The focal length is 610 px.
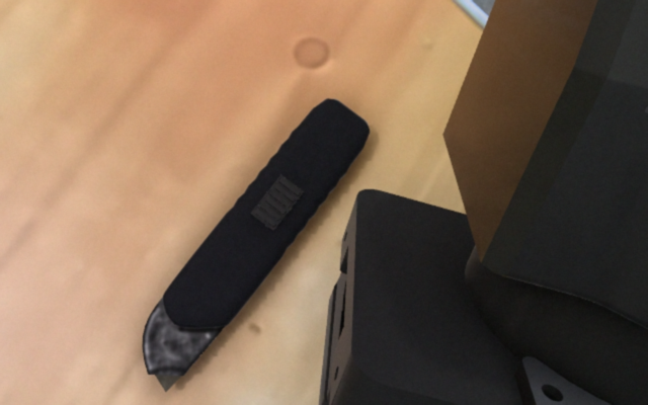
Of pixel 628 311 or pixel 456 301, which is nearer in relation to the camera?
pixel 628 311

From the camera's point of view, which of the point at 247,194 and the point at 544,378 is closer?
the point at 544,378

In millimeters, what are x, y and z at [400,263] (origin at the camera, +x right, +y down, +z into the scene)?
(15, 12, 121)

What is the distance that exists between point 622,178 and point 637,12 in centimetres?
2.0

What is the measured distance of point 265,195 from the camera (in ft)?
0.658

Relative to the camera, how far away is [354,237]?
0.126m

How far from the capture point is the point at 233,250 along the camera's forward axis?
19.8 cm

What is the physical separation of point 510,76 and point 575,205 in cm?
2.7

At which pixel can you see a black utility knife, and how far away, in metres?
(221, 285), 0.195 metres

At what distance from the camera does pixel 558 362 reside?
9.9cm

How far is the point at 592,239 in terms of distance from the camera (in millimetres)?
81

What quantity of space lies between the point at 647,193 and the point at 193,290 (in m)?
0.145

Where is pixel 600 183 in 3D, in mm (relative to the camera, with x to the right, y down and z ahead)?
(35, -2, 77)

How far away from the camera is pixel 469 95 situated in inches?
4.69

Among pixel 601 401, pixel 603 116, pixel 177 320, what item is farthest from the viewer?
pixel 177 320

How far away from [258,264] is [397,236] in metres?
0.078

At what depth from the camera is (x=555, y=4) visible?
8.6 centimetres

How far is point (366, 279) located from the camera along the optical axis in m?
0.112
